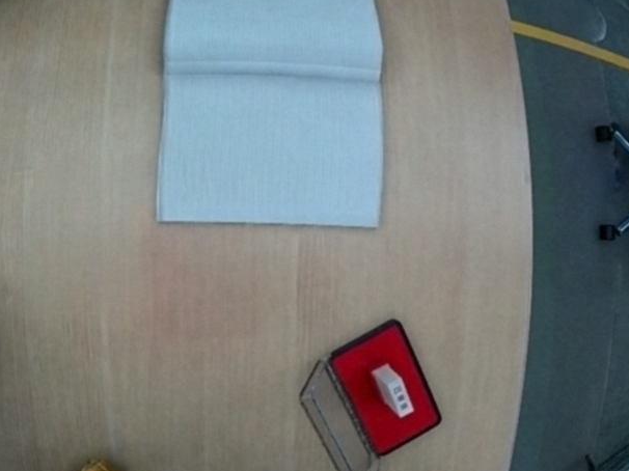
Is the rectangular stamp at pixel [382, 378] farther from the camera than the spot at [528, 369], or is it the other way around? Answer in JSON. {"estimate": "spot at [528, 369]"}
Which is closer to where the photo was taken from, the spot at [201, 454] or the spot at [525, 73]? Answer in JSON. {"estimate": "spot at [201, 454]"}
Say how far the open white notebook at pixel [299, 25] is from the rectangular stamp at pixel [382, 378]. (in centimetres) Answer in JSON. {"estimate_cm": 33.8}
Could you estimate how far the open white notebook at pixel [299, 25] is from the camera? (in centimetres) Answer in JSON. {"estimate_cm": 40.8}
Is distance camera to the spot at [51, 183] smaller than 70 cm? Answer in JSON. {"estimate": true}
